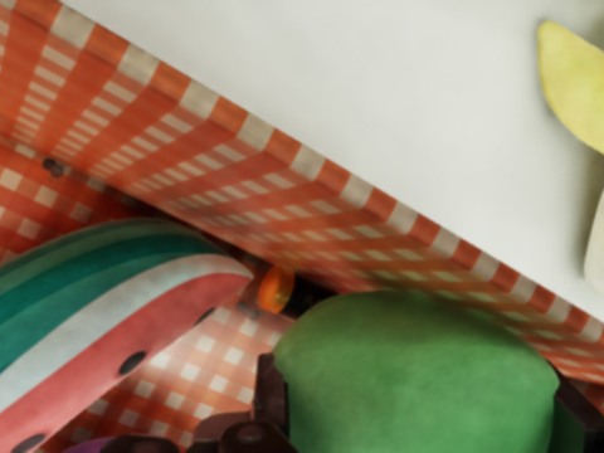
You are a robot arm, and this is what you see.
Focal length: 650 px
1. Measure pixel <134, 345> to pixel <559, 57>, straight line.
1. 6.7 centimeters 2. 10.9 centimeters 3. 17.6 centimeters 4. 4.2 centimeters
3. 17.6 centimeters
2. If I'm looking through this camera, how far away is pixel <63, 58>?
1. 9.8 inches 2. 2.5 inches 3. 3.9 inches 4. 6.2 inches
3. 3.9 inches
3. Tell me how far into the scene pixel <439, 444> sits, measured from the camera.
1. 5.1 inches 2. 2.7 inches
1. 5.1 inches
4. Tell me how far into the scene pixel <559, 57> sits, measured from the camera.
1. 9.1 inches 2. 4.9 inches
1. 9.1 inches
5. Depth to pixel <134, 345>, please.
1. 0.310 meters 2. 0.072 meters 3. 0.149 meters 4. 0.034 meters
3. 0.149 meters
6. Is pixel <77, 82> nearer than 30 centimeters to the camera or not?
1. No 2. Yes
2. Yes
